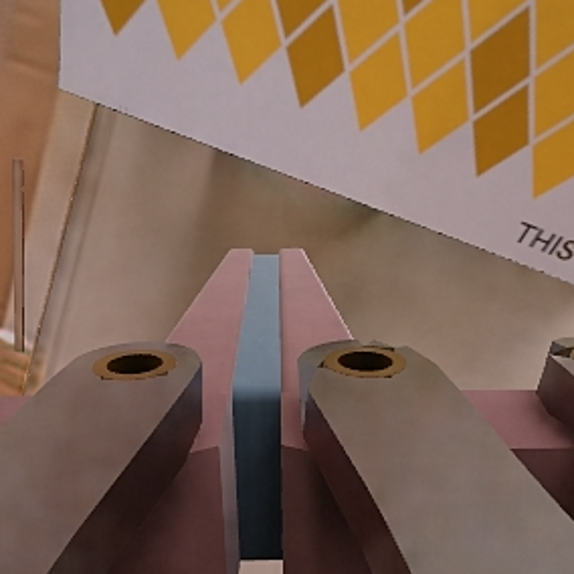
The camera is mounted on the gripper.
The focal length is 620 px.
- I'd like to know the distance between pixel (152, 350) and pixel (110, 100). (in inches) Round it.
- 9 in.
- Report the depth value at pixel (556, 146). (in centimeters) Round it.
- 24 cm.
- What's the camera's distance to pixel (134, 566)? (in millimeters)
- 43 mm.
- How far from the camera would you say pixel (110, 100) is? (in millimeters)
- 262 mm.
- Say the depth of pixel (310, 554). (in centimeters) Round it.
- 4 cm.
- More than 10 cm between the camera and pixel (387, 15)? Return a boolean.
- True
